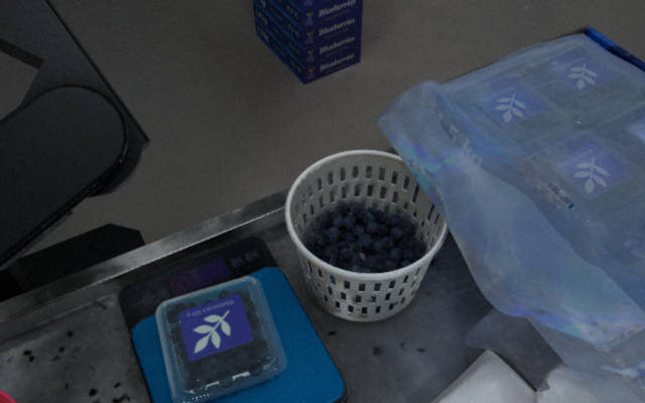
### Compare the depth of the white basket seen at column 391, row 160 and the surface at column 148, row 164. Which is farther?
The surface at column 148, row 164

### please estimate depth for the clear clamshell seen at column 225, row 318
60.5 centimeters

### How much farther from the camera is the surface at column 249, row 268 than the surface at column 48, row 64?
23.7 centimeters

### how much farther is the surface at column 170, row 125 compared to the surface at column 59, row 137
170.1 centimeters

### How far would I have to move to get from the clear clamshell seen at column 225, row 318 to the surface at column 293, row 311 in a straight line?
8.2 centimeters

